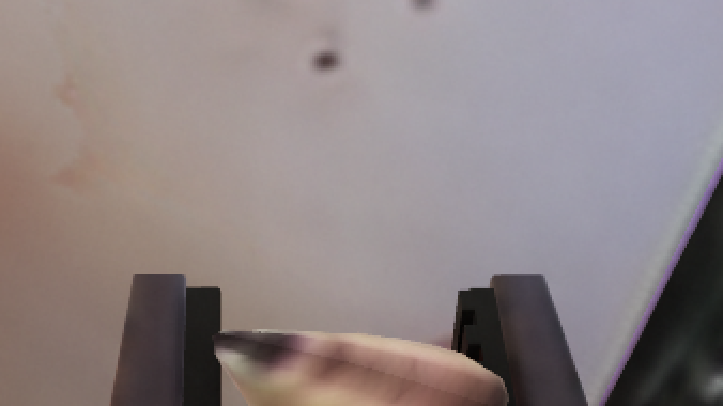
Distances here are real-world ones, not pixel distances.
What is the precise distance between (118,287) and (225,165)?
2.7cm

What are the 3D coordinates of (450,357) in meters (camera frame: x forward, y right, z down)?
(0.121, 0.007, 0.012)

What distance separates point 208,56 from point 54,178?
2.9cm

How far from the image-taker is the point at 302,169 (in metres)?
0.193

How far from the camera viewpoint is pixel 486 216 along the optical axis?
0.194 metres

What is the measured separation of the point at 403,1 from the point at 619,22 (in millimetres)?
24

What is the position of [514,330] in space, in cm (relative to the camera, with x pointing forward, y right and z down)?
(13.1, 1.2, 1.0)

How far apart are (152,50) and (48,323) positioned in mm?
50

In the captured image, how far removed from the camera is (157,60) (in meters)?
0.186

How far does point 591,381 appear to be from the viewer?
0.684 feet

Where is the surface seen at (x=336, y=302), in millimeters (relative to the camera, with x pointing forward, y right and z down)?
(206, -3, 13)

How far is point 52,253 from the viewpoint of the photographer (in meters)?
0.207

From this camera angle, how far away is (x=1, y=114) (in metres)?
0.194

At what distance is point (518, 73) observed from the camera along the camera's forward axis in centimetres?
18.1

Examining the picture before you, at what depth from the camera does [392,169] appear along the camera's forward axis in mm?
191

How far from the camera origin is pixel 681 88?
0.179 m
